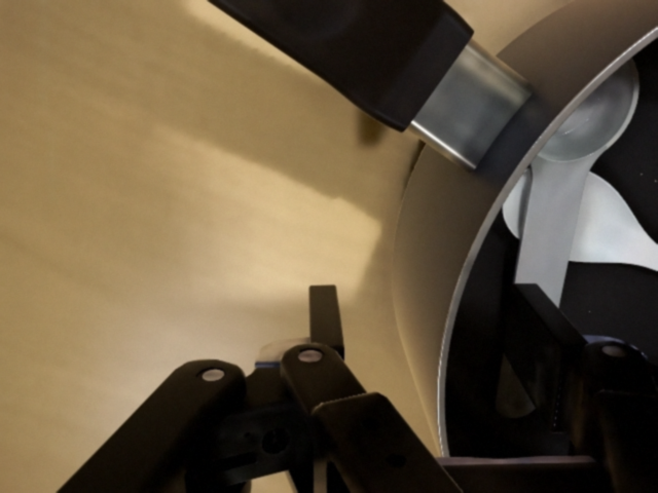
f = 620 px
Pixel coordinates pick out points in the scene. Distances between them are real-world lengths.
Q: Distance of point (452, 442) relative to point (48, 156)?
A: The estimated distance from point (452, 442) to point (48, 156) is 0.172 m.
Q: What's the straight distance from point (440, 0) over to point (143, 61)?
A: A string stretched from point (440, 0) to point (143, 61) would measure 0.111 m.
Q: Is it the case that point (143, 61) lies farther from the camera than point (440, 0)? Reply YES or NO.
A: YES.
Q: Which is further into the scene, point (276, 368) or point (452, 442)?
A: Of the pair point (276, 368) and point (452, 442), the one farther out is point (452, 442).
Q: How far do you reckon point (656, 323) is from point (139, 294)?
A: From point (656, 323) to point (139, 294) it is 0.202 m.
Q: Point (656, 323) closer than 0.1 m to the lens? Reply YES or NO.
A: NO.
